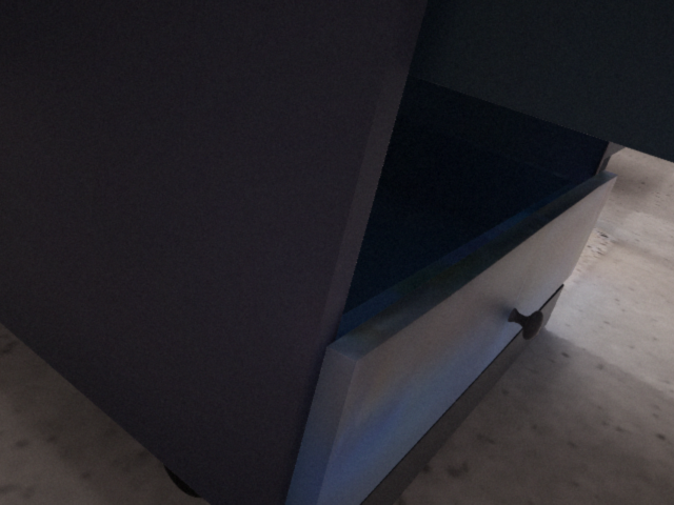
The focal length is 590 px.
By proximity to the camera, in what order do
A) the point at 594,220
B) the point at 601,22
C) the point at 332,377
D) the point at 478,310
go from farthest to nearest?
1. the point at 594,220
2. the point at 478,310
3. the point at 332,377
4. the point at 601,22

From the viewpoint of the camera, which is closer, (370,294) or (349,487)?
(349,487)

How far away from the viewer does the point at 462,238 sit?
28.96 inches

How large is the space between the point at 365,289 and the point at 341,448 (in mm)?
266

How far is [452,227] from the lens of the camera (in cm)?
76.0

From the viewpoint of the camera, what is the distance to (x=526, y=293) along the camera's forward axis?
21.94 inches

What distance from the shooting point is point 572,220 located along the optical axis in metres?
0.60

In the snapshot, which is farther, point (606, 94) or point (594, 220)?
point (594, 220)

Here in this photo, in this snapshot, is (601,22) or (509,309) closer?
(601,22)

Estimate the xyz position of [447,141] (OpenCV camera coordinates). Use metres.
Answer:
(0.148, -0.149, 0.792)

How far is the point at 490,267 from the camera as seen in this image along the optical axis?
1.299 feet

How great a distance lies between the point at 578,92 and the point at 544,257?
0.37 meters

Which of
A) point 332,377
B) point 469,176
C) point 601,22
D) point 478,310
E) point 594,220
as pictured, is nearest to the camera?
point 601,22

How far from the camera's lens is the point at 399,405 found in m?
0.36

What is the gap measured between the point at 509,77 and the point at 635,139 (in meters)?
0.05

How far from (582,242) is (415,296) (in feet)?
1.60

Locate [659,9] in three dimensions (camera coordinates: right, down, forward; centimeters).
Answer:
(10.5, -7.9, 19.3)

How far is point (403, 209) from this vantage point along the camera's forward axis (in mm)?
779

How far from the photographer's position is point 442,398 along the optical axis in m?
0.45

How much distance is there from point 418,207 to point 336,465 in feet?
1.75

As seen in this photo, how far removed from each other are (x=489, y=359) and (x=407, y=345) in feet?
0.83

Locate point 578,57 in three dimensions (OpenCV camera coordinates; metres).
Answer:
(0.086, -0.069, 0.210)

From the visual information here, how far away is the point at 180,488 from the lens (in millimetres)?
450
